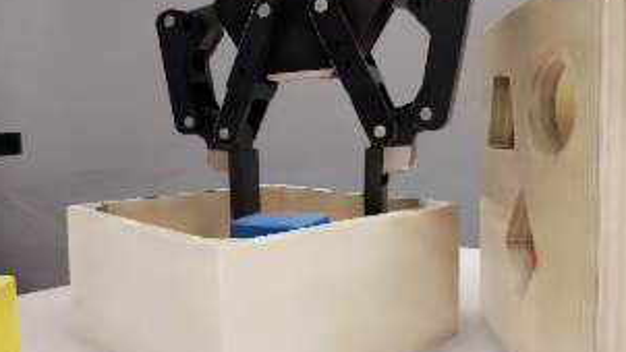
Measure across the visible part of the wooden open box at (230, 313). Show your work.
Actual size ≈ 17.6 cm
Opposite edges: (74, 330), (459, 290)
Apparent size = √((459 - 74)² + (330 - 290)²) = 387 px
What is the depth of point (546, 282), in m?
0.181
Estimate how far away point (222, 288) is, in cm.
16.8
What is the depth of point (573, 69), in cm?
15.6
